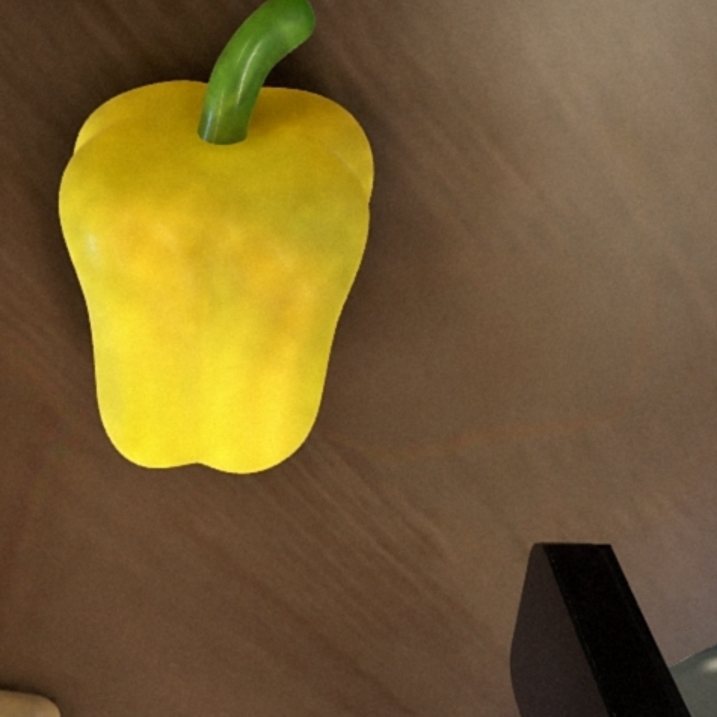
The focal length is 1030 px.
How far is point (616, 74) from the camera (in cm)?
16.7
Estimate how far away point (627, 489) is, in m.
0.216
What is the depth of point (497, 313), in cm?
19.2
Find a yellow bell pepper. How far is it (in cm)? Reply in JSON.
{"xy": [183, 240], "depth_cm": 13.6}
